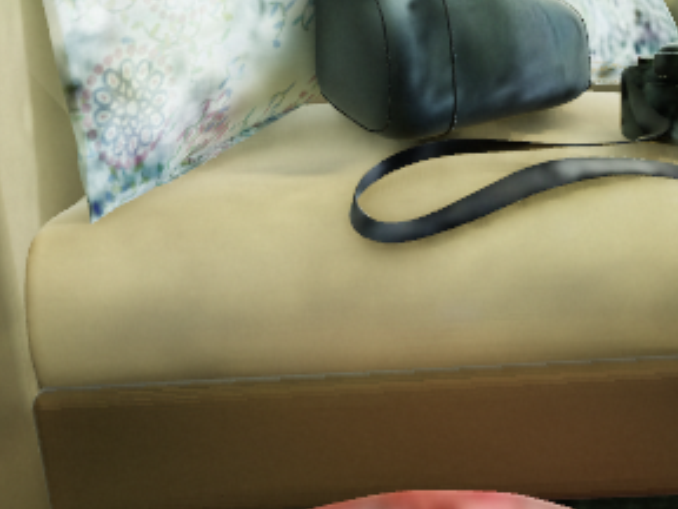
In three-dimensional space, how far apart are the spot at pixel (278, 406) and the dark grey bag at (389, 57)? Measure in feet. Leave out the unit.
Answer: 1.0
Estimate the camera's range to the dark grey bag at (389, 57). Measure in feet. Leave out the unit.
Answer: 9.4
How far away does the spot at pixel (474, 441) sit from the point where this was shot? Measure in feet. Leave out the unit.
Answer: 9.3
please estimate depth for the spot at pixel (213, 53)
Measure in feet. Leave out the unit.
Answer: 9.7
What's the distance from my viewpoint to the spot at pixel (674, 389)? Measure in feet. Leave out the unit.
Answer: 9.1
What's the camera depth reading for the spot at pixel (594, 62)? Measure in feet. Leave out the unit.
Answer: 10.4
Estimate how far from the lens the spot at pixel (278, 406) is. Measure in feet. Leave out the unit.
Answer: 9.4
